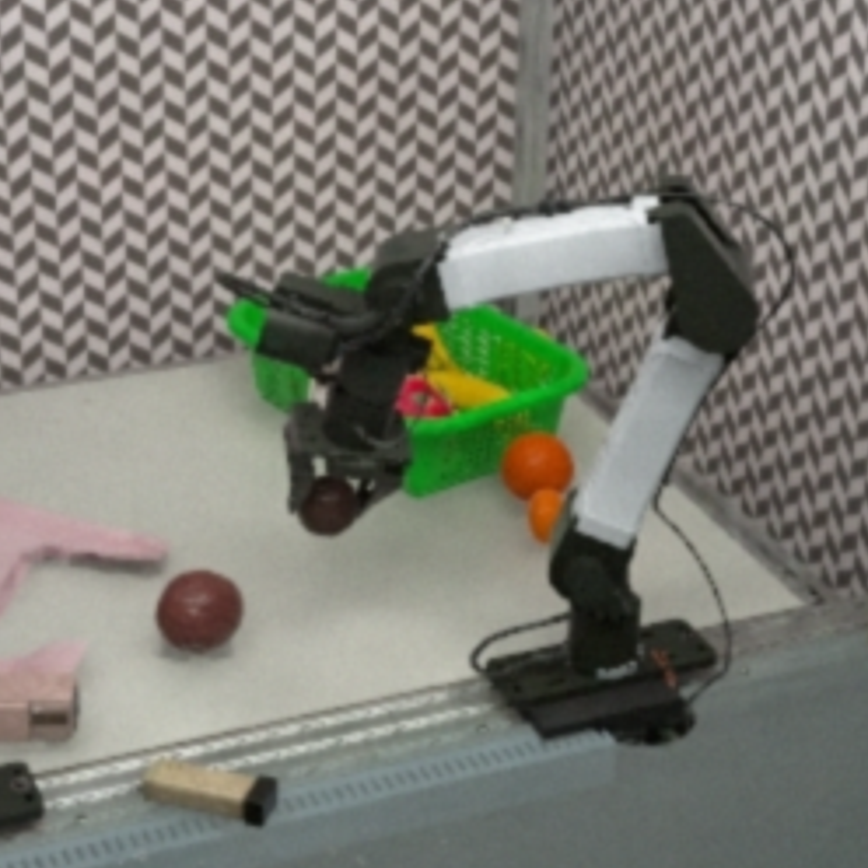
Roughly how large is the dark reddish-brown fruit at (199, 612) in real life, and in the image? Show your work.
Physical size ≈ 8.0 cm
Opposite edges: (154, 612), (245, 612)
Size in the image = 245 − 154 = 91 px
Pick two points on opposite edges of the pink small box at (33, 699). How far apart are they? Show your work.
Physical size ≈ 5.6 cm
Opposite edges: (33, 672), (33, 738)
Size in the image = 738 − 672 = 66 px
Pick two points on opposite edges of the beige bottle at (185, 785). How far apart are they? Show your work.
Physical size ≈ 8.6 cm
Opposite edges: (143, 777), (244, 798)
Size in the image = √((244 − 143)² + (798 − 777)²) = 103 px
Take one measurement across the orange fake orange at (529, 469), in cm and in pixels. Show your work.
Physical size ≈ 7.3 cm
Opposite edges: (500, 469), (574, 469)
Size in the image = 574 − 500 = 74 px
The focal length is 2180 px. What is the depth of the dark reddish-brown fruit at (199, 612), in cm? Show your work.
Depth = focal length × physical size ÷ size in the image = 2180 × 8.0 ÷ 91 = 191.6 cm
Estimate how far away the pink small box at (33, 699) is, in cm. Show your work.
Depth = focal length × physical size ÷ size in the image = 2180 × 5.6 ÷ 66 = 185.0 cm
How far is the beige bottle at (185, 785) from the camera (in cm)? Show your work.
Depth = focal length × physical size ÷ size in the image = 2180 × 8.6 ÷ 103 = 182.0 cm
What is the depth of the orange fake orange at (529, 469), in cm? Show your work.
Depth = focal length × physical size ÷ size in the image = 2180 × 7.3 ÷ 74 = 215.1 cm
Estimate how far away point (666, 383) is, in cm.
175.9
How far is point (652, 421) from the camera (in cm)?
177.8
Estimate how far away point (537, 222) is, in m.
1.735
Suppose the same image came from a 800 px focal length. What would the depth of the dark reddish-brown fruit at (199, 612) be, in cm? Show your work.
Depth = focal length × physical size ÷ size in the image = 800 × 8.0 ÷ 91 = 70.3 cm
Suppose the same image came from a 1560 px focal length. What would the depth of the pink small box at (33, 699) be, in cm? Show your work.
Depth = focal length × physical size ÷ size in the image = 1560 × 5.6 ÷ 66 = 132.4 cm
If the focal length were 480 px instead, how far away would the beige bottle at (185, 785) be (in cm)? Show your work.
Depth = focal length × physical size ÷ size in the image = 480 × 8.6 ÷ 103 = 40.1 cm
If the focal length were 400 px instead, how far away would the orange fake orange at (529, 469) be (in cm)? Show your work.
Depth = focal length × physical size ÷ size in the image = 400 × 7.3 ÷ 74 = 39.5 cm
